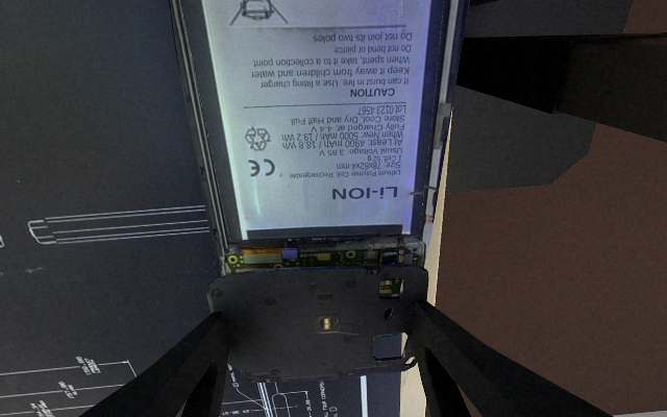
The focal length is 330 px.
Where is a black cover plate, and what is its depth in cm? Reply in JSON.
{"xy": [316, 315], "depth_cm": 10.5}
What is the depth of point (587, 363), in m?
1.321
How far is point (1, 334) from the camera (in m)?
0.130
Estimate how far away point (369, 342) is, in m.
0.111
